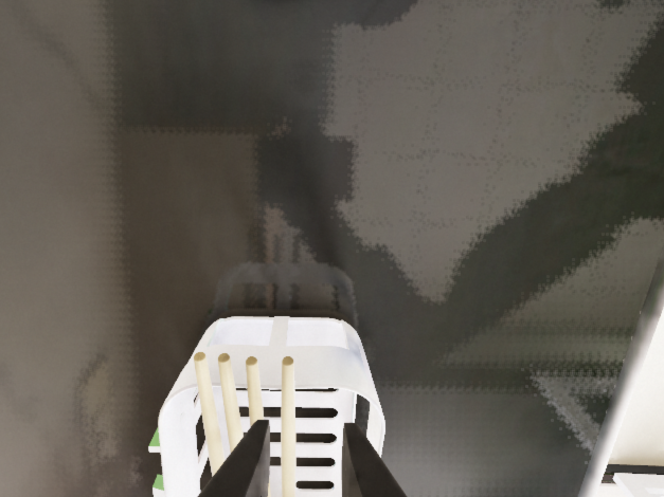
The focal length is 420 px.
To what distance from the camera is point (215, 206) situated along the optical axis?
0.695ft

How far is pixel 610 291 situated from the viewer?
243 millimetres

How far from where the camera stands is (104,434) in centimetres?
25.9

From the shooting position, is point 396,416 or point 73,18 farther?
point 396,416

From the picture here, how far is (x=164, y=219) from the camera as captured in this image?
21.2 centimetres

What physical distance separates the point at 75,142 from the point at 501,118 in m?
0.208

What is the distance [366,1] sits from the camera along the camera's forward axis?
0.183m

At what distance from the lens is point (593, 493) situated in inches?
11.80

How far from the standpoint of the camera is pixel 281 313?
23.6cm

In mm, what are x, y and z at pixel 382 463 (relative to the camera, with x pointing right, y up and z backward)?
(9, -39, -77)

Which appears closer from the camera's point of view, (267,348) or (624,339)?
(267,348)

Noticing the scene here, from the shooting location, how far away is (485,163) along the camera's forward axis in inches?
8.38

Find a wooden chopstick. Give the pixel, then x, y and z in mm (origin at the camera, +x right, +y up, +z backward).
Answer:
[227, 384], at (-42, -53, -162)

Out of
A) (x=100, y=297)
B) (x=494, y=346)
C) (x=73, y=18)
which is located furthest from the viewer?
(x=494, y=346)

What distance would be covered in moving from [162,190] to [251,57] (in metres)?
0.079

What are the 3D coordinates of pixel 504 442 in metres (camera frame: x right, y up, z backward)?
(0.108, -0.123, -0.278)

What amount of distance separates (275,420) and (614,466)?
5.316ft

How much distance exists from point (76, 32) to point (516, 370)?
0.293m
